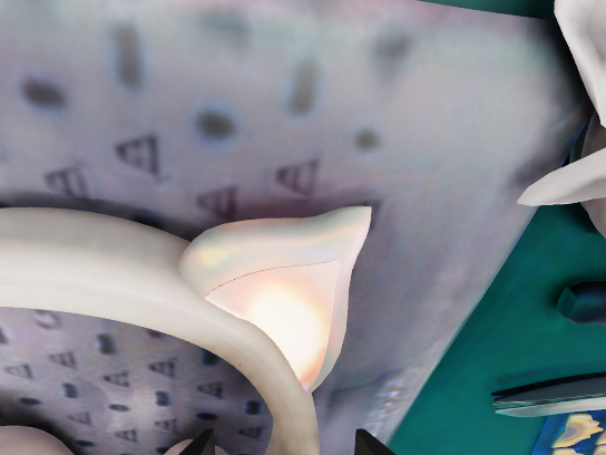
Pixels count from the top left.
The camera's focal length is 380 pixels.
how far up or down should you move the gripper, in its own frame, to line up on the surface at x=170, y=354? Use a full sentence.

In the gripper frame, the vertical correction needed to align with the surface at x=170, y=354 is 2.3 cm up.

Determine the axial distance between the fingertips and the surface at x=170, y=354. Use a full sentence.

Ignoring sideways offset, the surface at x=170, y=354 is ahead of the fingertips along the gripper's axis by 2.1 cm.

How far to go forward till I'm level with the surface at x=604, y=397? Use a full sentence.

Looking down the gripper's axis, the fingertips are behind the surface at x=604, y=397 by 5.0 cm.

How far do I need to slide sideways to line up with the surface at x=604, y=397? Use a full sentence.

The arm's lateral step to align the jaws with the surface at x=604, y=397 is 15.7 cm right.

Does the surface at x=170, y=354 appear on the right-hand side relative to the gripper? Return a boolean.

False

